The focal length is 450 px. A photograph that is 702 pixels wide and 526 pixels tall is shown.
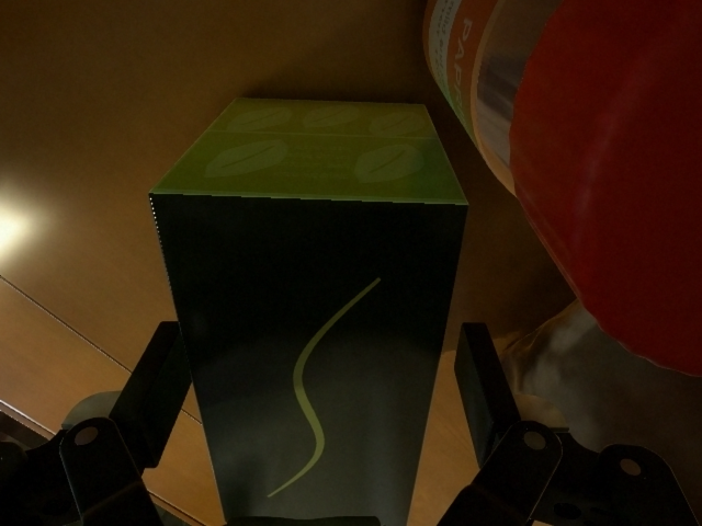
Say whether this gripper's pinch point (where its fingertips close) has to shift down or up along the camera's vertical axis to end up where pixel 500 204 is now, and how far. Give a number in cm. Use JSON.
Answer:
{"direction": "up", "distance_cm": 4.2}

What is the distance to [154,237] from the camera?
7.66 inches

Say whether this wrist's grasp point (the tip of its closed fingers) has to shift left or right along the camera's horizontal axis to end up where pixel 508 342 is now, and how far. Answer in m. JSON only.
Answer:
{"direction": "right", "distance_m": 0.086}

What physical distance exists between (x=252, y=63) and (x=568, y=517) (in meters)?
0.160

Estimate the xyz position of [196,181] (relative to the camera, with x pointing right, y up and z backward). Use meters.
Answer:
(-0.034, 0.018, -0.099)

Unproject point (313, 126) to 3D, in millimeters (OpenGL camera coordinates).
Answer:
(-11, 41, -135)

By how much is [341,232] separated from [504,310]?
0.139 metres

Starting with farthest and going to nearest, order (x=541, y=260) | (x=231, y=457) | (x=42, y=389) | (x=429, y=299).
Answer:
(x=42, y=389), (x=541, y=260), (x=231, y=457), (x=429, y=299)

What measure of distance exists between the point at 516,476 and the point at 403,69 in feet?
0.419

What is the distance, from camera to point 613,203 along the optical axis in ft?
0.133

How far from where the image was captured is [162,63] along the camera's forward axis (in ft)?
0.512

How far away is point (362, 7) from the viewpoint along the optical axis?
14.5cm

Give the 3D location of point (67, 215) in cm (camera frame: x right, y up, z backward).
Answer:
(-11.9, 2.0, -19.0)

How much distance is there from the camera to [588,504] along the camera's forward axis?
97mm

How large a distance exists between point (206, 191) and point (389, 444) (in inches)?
3.67

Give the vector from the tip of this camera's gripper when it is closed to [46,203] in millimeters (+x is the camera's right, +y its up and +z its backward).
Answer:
(-117, 43, -31)

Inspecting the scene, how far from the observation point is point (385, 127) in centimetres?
13.6

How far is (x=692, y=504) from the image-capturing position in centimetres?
10.8

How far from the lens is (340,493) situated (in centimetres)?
15.4

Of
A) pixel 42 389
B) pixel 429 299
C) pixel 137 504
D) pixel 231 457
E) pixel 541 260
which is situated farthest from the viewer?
pixel 42 389

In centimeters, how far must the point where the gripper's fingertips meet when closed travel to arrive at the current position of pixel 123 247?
10.3

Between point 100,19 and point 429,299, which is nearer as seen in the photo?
point 429,299

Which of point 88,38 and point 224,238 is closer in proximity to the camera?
point 224,238

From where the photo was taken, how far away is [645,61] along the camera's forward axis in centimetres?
3.5

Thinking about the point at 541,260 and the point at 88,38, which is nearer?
the point at 88,38

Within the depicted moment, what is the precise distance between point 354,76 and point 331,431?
4.63 inches

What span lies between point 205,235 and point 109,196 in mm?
110
